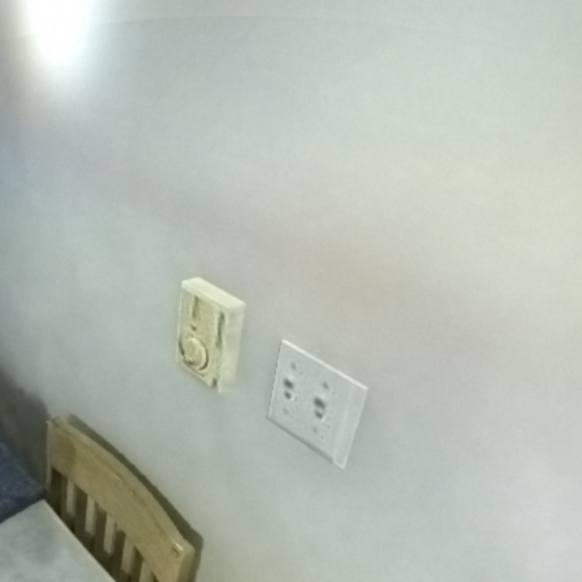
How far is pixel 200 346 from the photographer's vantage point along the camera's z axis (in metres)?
0.600

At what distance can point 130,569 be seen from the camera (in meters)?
0.801

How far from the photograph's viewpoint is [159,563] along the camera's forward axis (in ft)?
2.342

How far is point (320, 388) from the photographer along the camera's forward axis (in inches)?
20.66

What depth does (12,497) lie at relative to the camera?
0.858 m

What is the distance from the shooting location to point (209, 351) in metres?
0.600

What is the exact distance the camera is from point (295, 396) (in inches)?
21.49

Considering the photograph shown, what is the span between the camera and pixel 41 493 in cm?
88.4

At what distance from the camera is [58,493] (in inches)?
36.82
